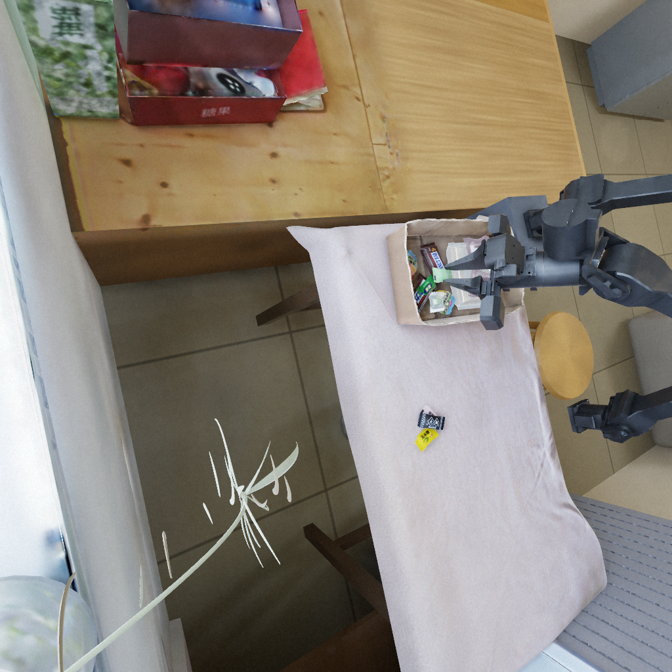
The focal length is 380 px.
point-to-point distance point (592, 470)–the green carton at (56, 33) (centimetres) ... 259.7
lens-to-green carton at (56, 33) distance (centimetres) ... 53.5
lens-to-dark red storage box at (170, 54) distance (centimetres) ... 67.8
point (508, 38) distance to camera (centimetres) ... 132.1
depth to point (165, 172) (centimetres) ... 76.3
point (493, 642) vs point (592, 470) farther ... point (592, 470)
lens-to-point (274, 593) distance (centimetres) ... 122.3
